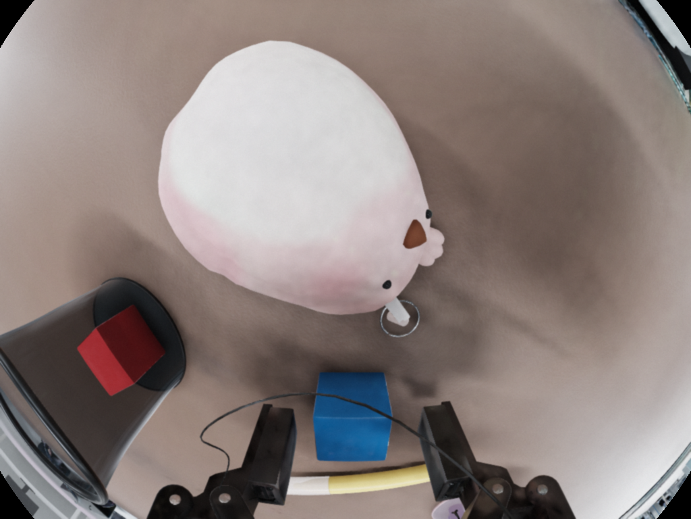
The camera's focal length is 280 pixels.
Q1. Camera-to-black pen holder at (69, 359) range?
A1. 6 cm

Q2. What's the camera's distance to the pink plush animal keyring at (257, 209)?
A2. 5 cm

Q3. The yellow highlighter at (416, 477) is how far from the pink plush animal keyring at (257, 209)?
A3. 20 cm

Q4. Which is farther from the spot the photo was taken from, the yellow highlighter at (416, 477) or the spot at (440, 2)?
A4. The yellow highlighter at (416, 477)

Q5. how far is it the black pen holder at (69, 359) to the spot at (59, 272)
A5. 13 cm

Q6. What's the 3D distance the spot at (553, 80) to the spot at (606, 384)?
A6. 24 cm

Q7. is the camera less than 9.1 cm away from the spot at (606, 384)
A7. No

